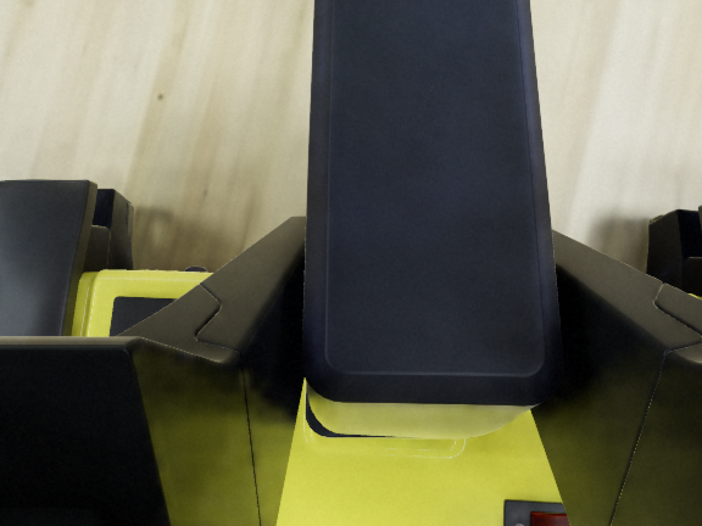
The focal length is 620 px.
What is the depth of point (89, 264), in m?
0.169
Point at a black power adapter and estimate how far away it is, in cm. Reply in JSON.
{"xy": [460, 127], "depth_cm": 7.8}
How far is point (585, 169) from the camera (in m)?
0.193
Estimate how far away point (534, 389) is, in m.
0.069
